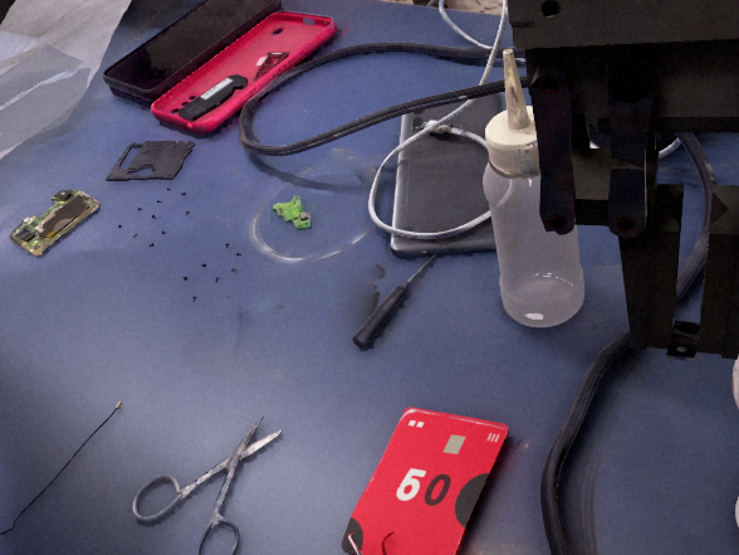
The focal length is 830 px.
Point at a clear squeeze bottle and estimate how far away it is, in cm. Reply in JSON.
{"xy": [551, 259], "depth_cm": 40.6}
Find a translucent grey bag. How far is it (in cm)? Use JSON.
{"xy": [20, 82], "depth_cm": 72.0}
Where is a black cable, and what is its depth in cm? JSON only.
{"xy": [448, 50], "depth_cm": 63.6}
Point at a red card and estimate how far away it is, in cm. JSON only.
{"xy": [427, 491], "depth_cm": 39.0}
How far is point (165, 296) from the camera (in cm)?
54.5
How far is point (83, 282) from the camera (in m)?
0.58
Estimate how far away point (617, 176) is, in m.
0.23
